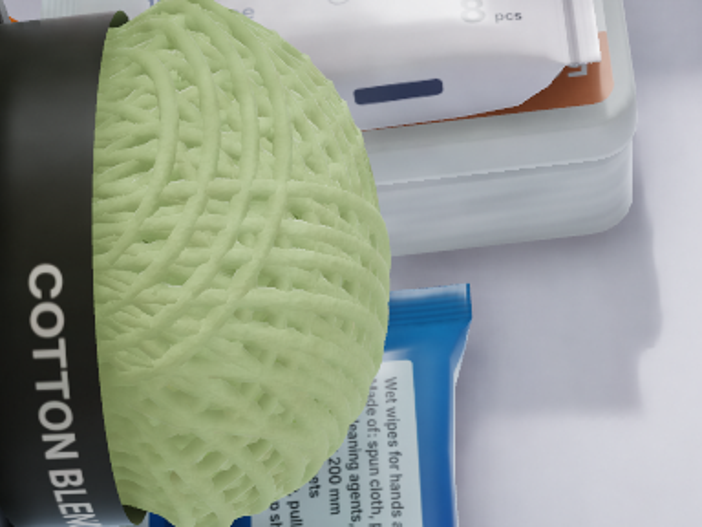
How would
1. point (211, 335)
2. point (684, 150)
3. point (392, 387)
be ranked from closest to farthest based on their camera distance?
point (211, 335) < point (392, 387) < point (684, 150)

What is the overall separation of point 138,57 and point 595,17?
101 mm

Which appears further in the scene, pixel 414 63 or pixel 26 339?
pixel 414 63

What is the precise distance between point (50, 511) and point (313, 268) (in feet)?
0.15

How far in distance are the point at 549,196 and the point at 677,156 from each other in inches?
1.23

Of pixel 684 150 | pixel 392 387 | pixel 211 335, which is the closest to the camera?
pixel 211 335

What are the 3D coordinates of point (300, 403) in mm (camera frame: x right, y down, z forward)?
(-6, 18, 319)

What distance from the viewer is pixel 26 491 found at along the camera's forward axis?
32.1 cm

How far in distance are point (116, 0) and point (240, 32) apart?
83 millimetres

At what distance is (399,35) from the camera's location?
1.319ft

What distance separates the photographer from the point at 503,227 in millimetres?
429

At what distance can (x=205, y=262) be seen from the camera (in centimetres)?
31.1

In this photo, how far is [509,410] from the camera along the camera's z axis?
1.356ft

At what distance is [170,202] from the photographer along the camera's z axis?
313 millimetres

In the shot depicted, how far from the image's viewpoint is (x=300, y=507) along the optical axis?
38.7cm

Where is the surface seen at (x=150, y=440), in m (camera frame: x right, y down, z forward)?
(-0.025, 0.022, 0.314)

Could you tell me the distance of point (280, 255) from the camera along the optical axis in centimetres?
31.6

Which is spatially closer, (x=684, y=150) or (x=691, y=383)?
(x=691, y=383)

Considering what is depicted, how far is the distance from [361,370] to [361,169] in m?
0.03

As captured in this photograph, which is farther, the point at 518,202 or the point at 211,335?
the point at 518,202

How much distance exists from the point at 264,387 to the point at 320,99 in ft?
0.14

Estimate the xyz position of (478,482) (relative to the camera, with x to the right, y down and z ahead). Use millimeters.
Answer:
(20, 35, 406)

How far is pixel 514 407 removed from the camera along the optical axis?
0.41m
